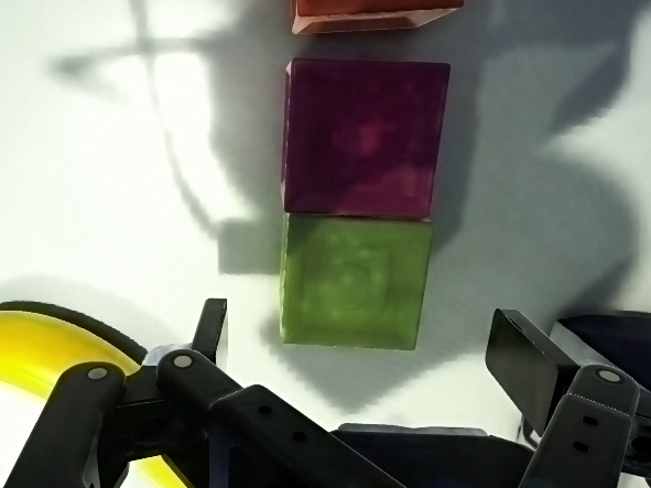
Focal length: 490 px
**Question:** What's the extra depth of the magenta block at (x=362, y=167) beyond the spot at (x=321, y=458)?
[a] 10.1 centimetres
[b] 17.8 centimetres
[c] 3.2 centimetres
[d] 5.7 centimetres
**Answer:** a

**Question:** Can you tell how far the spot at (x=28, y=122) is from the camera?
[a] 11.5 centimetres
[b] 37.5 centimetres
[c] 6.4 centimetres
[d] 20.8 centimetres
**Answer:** d

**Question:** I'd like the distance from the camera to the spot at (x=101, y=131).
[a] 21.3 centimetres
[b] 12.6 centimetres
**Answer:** a

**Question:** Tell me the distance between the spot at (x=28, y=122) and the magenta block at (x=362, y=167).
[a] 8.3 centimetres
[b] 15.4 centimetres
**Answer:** b

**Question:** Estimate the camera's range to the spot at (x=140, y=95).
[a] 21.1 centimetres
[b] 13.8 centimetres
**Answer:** a

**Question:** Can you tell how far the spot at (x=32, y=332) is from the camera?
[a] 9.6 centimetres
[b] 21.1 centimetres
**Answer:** b

